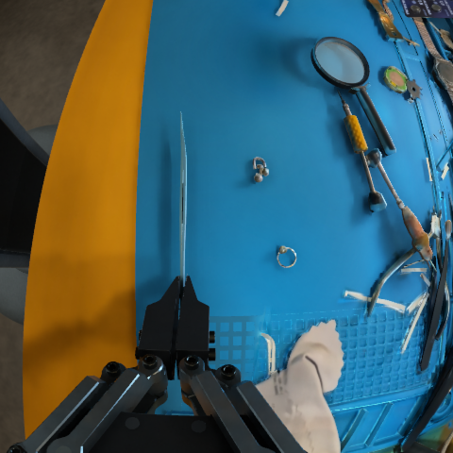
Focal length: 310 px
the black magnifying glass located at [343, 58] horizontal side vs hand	right
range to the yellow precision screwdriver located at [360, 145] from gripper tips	0.150 meters
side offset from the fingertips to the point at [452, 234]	right by 0.210 meters
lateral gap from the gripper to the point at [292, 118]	right by 0.076 meters
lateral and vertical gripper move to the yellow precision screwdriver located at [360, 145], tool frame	right by 0.122 meters; up by 0.066 meters
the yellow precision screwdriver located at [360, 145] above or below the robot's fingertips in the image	above
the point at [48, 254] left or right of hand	left
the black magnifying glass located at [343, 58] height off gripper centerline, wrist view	up by 0.130 meters
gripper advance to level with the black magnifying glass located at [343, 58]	0.101 meters
